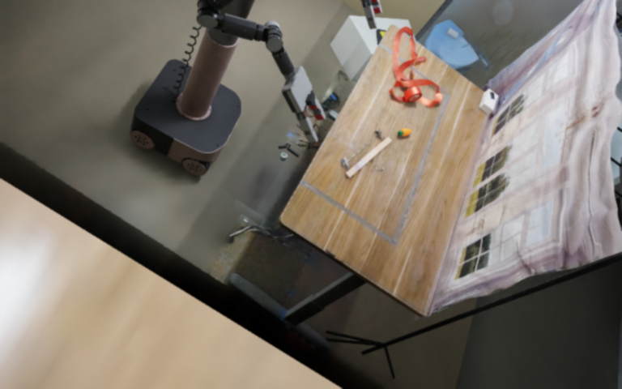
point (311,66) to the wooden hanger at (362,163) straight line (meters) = 1.61
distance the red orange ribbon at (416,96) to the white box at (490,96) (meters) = 0.55
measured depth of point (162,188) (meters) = 2.85
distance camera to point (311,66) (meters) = 3.73
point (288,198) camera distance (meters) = 3.17
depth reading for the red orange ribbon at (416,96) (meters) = 2.62
